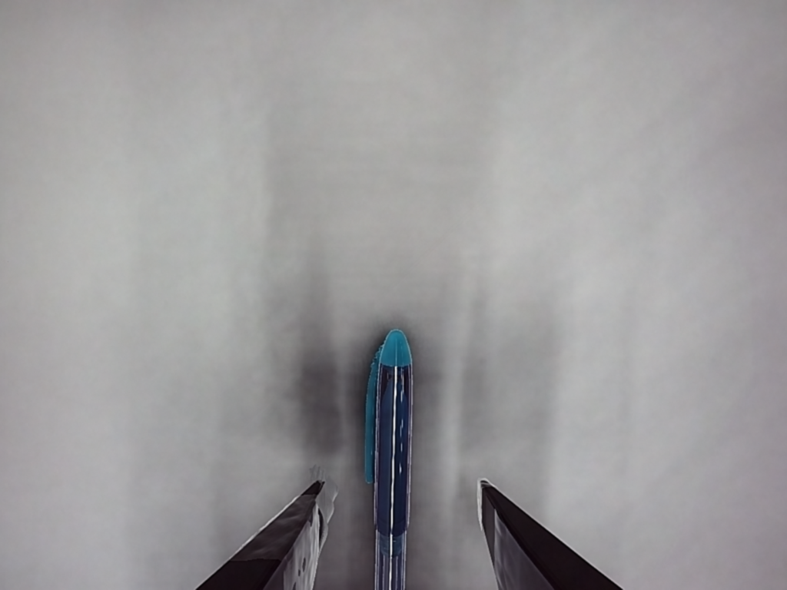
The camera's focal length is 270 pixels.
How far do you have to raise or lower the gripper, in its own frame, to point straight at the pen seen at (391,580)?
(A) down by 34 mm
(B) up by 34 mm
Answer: A
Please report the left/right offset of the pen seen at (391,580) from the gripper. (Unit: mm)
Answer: Left by 3 mm
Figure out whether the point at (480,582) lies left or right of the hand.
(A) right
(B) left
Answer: A
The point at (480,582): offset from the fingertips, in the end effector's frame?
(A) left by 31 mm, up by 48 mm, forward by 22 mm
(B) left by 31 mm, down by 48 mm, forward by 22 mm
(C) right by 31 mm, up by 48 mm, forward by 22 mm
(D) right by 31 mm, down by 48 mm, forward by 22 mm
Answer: D
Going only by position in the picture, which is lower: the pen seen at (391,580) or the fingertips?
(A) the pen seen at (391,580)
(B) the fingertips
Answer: A
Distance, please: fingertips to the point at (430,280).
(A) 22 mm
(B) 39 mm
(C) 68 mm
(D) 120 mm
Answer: C
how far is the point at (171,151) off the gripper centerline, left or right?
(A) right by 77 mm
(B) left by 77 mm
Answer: B
